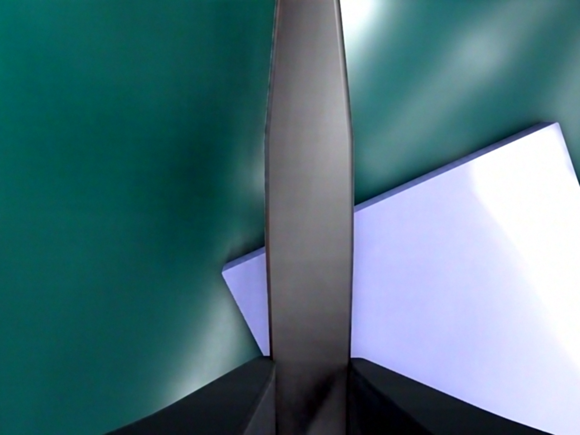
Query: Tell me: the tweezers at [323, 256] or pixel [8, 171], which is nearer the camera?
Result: tweezers at [323, 256]
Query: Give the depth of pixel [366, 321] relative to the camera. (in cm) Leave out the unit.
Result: 9.8
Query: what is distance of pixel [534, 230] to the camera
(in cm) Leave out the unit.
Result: 9.5
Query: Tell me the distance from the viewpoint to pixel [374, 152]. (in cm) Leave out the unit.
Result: 9.7
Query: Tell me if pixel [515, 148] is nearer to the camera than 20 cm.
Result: Yes.
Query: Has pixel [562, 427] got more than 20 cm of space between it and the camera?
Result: No.
